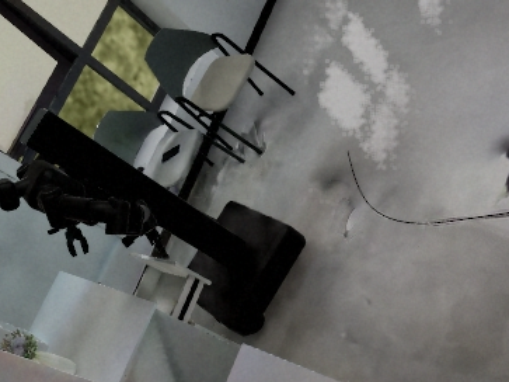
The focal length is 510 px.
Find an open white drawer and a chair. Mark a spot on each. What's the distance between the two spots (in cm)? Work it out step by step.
Open white drawer: pixel (159, 277), depth ≈ 249.9 cm
Chair: pixel (171, 58), depth ≈ 329.0 cm
Gap in the image plane ≈ 133.8 cm
Depth gap = 329.0 − 249.9 = 79.1 cm
Straight-line distance = √(gap in the image plane² + depth gap²) = √(133.8² + 79.1²) = 155.4 cm
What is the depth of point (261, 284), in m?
2.48
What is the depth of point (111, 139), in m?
3.24
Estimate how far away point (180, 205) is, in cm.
236.9
